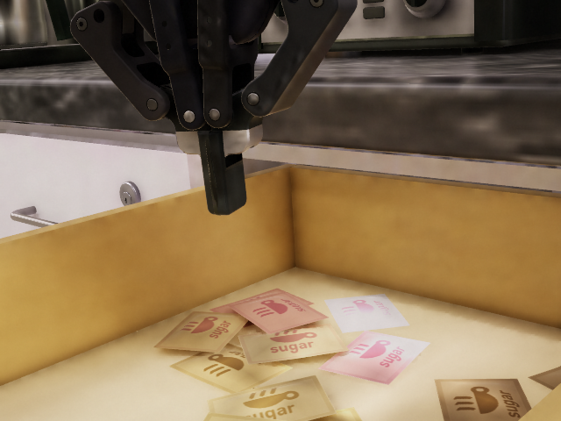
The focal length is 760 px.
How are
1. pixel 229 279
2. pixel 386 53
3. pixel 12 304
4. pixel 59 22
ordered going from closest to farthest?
pixel 12 304
pixel 229 279
pixel 386 53
pixel 59 22

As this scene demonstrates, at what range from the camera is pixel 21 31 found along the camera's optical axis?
3.118 feet

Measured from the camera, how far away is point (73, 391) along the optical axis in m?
0.421

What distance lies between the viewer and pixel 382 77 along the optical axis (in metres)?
0.440

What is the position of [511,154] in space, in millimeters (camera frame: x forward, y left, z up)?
(386, -117, 28)

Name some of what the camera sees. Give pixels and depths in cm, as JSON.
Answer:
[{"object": "packet", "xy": [233, 369], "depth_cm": 42.6}, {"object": "sugar packets", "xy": [363, 361], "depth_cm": 42.7}]

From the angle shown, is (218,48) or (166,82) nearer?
(218,48)

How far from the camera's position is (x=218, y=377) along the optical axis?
422mm

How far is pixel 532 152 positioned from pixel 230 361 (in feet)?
0.661

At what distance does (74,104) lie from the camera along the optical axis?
2.150 ft

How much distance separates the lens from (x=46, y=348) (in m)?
0.452

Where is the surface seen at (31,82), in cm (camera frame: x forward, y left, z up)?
(70.2, 23.0, 11.9)

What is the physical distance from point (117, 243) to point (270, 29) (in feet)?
1.073

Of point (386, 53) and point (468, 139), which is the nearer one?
point (468, 139)

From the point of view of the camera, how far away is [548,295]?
1.518ft

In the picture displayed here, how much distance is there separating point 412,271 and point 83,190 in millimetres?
319

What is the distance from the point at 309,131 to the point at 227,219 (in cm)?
10.7

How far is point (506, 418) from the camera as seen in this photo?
0.359 meters
